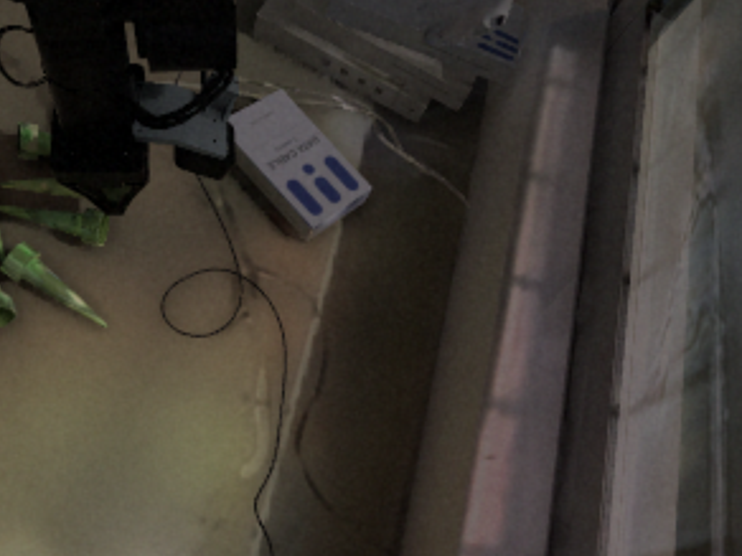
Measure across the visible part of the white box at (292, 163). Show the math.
Physical size ~ 14.4 cm
Opposite edges: (243, 109), (342, 217)
Size in the image = sqrt((342 - 243)**2 + (217 - 109)**2) = 147 px
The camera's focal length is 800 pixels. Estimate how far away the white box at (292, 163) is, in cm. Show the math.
Depth = focal length * physical size / size in the image = 800 * 14.4 / 147 = 78.4 cm
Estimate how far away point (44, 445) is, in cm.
65.1
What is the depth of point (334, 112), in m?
0.85
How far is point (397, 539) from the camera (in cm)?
70.8
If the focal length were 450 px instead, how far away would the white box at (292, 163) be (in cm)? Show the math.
Depth = focal length * physical size / size in the image = 450 * 14.4 / 147 = 44.1 cm
